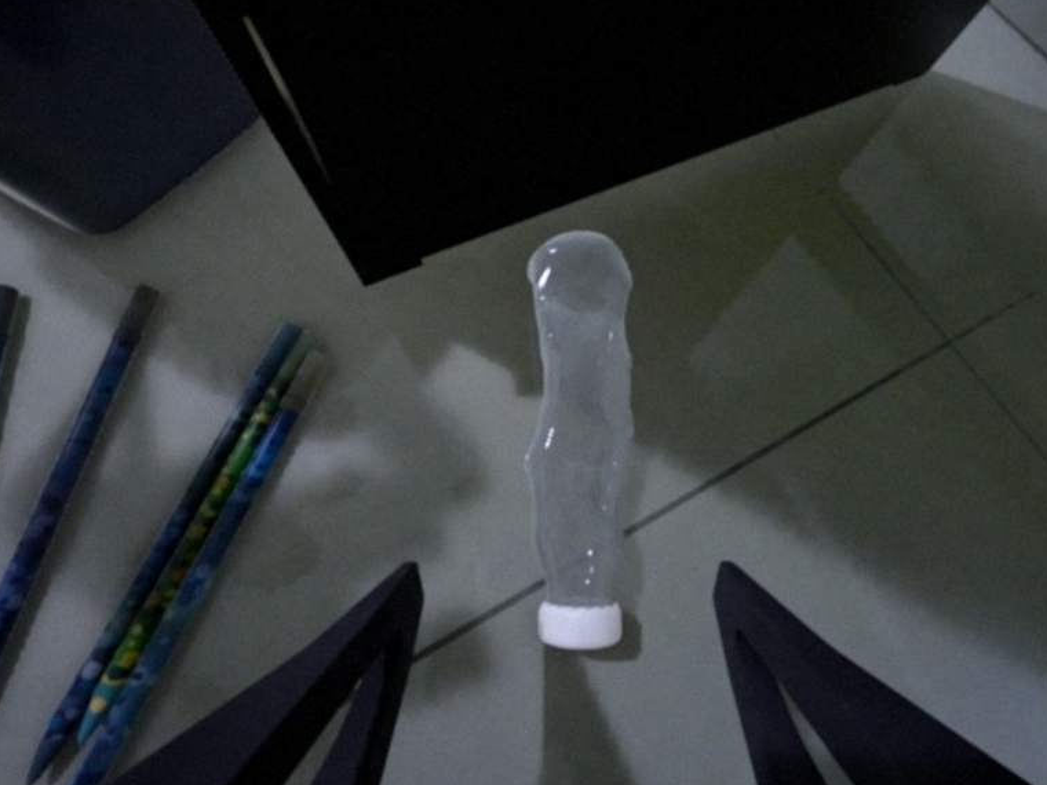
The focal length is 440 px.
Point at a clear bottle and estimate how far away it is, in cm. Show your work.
Location: (580, 368)
Endpoints: (578, 231), (578, 607)
Size in pixels = 607 - 231 = 376 px
True size ≈ 14.3 cm
Distance = focal length × true size / size in pixels = 440 × 14.3 / 376 = 16.7 cm
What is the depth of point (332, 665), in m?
0.071
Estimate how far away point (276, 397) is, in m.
0.181
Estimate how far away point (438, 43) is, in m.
0.132
